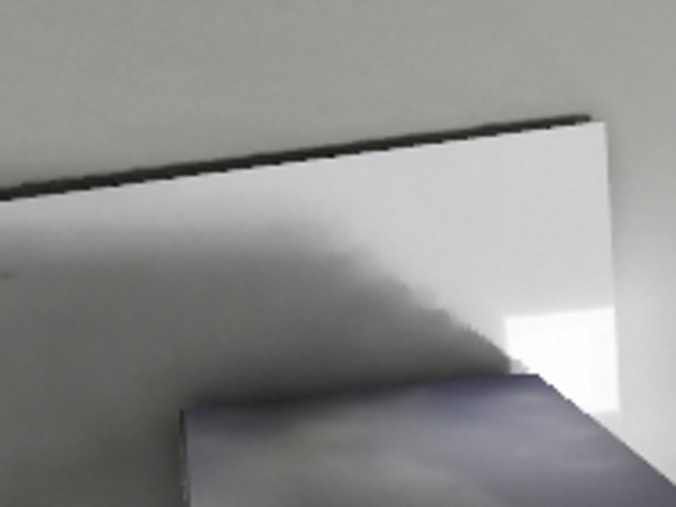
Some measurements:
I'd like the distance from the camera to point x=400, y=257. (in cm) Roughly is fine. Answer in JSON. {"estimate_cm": 23}
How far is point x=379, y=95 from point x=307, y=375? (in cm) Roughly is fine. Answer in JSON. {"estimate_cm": 8}
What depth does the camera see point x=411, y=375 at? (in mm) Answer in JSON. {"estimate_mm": 236}
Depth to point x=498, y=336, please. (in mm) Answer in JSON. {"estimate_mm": 239}
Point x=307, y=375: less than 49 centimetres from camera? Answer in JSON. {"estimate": true}
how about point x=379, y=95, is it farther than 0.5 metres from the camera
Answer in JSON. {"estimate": false}
